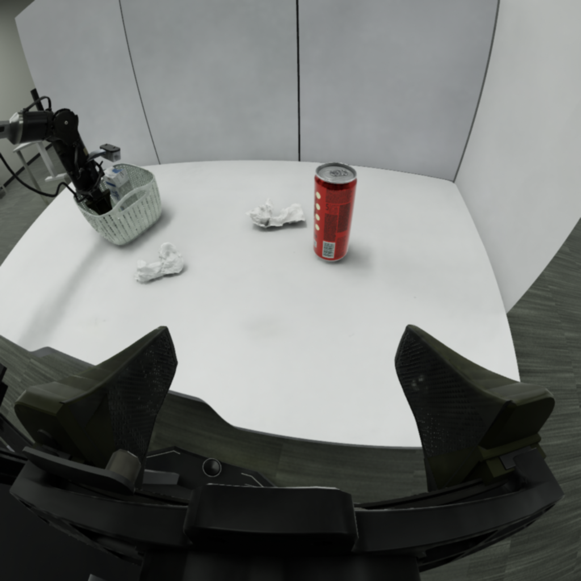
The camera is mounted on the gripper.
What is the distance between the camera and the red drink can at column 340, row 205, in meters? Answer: about 0.354 meters
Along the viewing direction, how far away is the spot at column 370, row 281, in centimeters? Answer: about 42.1 centimeters
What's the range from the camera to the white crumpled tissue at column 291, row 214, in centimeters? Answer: about 49.0 centimeters
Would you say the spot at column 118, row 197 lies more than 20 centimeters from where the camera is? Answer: yes
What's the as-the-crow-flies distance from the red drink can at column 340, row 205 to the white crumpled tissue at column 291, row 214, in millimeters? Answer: about 151 millimeters
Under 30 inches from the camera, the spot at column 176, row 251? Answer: yes
